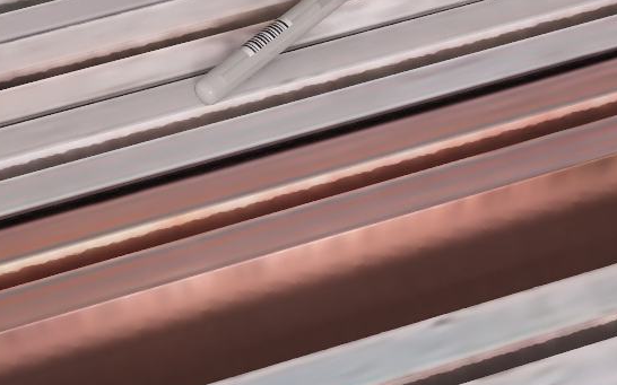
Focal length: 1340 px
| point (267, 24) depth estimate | 42.5 cm |
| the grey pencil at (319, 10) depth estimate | 41.8 cm |
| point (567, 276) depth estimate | 41.7 cm |
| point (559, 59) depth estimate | 40.7 cm |
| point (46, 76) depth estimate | 42.2 cm |
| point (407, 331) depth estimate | 34.3 cm |
